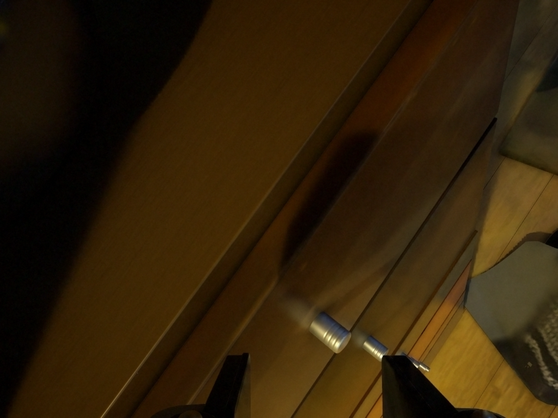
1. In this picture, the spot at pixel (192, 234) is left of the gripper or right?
Left, as far as I can tell.
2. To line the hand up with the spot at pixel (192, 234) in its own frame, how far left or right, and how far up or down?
To line the gripper up with the spot at pixel (192, 234) in its own frame, it should move 4.1 cm to the left and 4.4 cm up.
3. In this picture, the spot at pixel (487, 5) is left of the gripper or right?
Right, as far as I can tell.
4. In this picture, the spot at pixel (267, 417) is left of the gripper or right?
Left, as far as I can tell.
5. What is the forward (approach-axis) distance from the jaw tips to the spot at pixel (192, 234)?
The spot at pixel (192, 234): 1.9 cm.
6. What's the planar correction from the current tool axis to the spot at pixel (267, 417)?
Move 1.6 cm to the left and 5.0 cm down.
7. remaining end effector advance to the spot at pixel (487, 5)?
Still 3.0 cm.
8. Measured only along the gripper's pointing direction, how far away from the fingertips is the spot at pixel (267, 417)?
7.9 cm.
